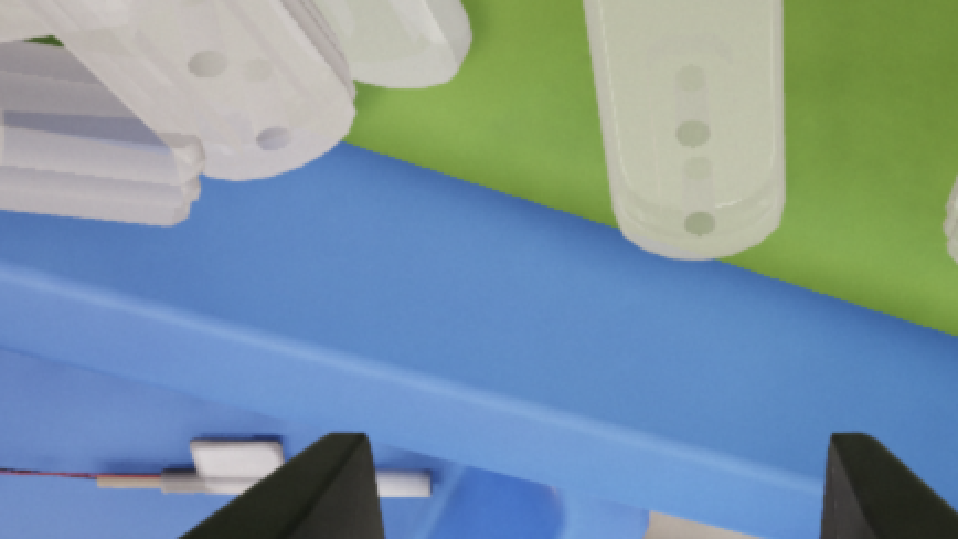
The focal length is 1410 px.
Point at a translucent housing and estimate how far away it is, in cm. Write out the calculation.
Position in the image: (720, 80)
Edge pixels: (593, 78), (783, 63)
Apparent size = √((783 − 593)² + (78 − 63)²) = 191 px
Physical size ≈ 2.1 cm
Depth = focal length × physical size / apparent size = 1410 × 2.1 / 191 = 15.5 cm
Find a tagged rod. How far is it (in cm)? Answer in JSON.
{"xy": [224, 471], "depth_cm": 25.2}
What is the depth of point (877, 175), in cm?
18.3
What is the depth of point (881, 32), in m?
0.166
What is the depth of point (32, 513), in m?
0.266
